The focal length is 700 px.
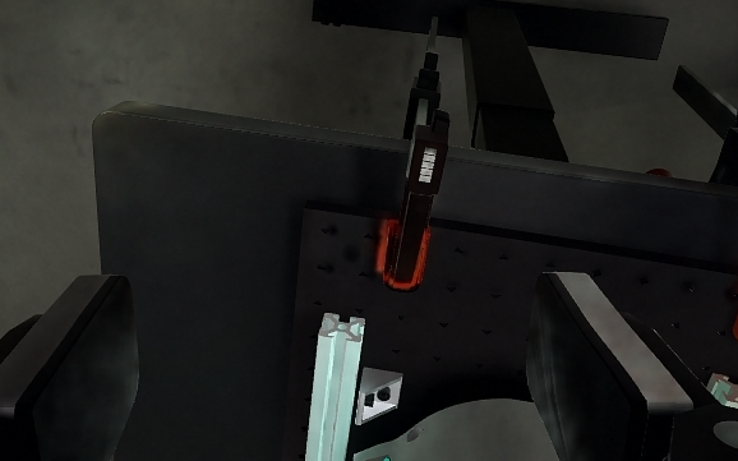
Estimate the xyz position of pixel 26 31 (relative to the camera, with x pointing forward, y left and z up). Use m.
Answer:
(1.399, 0.700, 0.407)

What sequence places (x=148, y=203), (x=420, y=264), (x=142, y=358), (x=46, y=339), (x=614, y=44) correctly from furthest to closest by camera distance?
(x=614, y=44)
(x=142, y=358)
(x=148, y=203)
(x=420, y=264)
(x=46, y=339)

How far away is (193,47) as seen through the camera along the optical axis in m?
1.382

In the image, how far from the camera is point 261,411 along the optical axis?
0.492m

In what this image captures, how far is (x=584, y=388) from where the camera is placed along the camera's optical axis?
3.48 inches

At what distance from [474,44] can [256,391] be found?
63.7 centimetres

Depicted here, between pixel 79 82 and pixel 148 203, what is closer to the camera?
pixel 148 203

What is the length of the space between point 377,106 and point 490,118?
0.730 meters

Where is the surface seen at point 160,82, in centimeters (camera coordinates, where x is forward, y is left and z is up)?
(142.2, 42.9, 30.4)

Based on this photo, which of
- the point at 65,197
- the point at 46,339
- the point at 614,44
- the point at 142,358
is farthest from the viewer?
the point at 65,197

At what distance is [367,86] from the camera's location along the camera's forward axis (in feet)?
4.545

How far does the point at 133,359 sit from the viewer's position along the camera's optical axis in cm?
10.9

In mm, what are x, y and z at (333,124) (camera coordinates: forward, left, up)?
(1428, 72, 216)

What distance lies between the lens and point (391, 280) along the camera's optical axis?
0.401 metres

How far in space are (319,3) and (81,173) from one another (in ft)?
2.235

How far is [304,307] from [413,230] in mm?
101

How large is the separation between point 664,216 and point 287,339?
0.784 feet

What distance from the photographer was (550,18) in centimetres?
123.3

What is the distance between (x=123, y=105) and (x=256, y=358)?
185mm

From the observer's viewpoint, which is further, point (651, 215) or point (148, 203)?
point (148, 203)

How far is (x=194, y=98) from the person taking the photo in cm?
143.1

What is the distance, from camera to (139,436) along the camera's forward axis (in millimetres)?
515

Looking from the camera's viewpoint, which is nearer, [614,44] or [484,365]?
[484,365]
